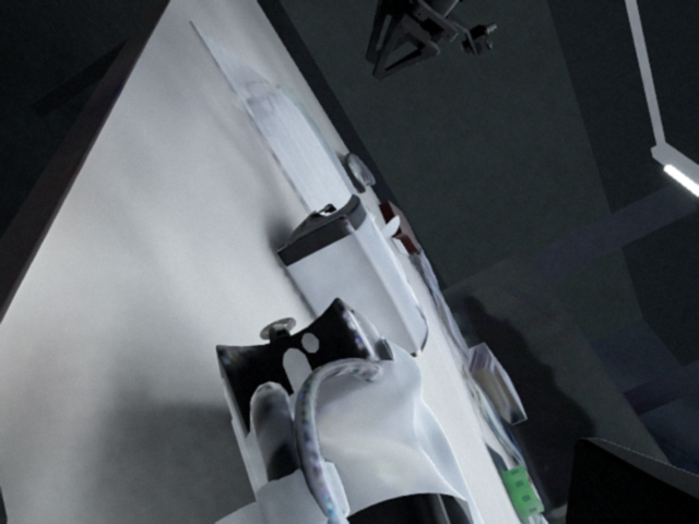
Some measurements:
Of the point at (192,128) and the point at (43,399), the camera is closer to the point at (43,399).
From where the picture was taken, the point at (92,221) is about 363 millimeters away.
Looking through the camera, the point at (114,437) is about 288 millimeters away.
